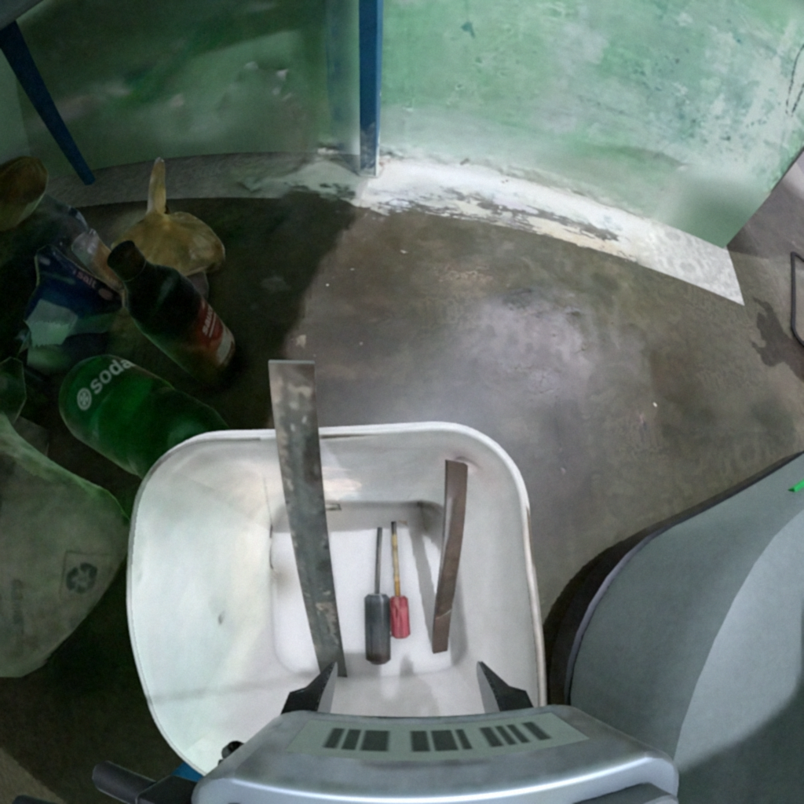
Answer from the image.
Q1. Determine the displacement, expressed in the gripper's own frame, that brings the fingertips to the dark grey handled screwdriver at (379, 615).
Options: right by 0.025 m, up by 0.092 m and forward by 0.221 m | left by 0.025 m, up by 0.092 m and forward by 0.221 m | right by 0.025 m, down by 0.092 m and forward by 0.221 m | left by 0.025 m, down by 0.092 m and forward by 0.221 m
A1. left by 0.025 m, down by 0.092 m and forward by 0.221 m

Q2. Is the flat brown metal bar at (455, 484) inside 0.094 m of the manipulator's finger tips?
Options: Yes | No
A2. No

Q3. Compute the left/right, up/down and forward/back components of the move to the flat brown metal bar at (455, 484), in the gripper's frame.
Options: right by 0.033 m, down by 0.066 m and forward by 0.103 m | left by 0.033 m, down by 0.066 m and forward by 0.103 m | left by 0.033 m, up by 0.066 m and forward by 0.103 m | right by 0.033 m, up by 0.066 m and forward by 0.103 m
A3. right by 0.033 m, up by 0.066 m and forward by 0.103 m

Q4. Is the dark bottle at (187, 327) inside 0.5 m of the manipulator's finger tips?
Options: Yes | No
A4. Yes

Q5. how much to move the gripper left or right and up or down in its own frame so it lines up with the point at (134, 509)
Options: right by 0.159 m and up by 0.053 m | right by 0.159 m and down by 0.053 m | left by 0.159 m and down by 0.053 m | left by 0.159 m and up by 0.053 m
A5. left by 0.159 m and up by 0.053 m

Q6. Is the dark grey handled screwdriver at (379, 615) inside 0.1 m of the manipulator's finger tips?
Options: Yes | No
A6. No

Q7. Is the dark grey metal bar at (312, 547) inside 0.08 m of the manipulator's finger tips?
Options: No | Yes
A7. No

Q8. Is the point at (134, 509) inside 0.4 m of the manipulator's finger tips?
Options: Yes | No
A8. Yes

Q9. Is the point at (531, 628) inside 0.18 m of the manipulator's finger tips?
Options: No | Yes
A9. Yes

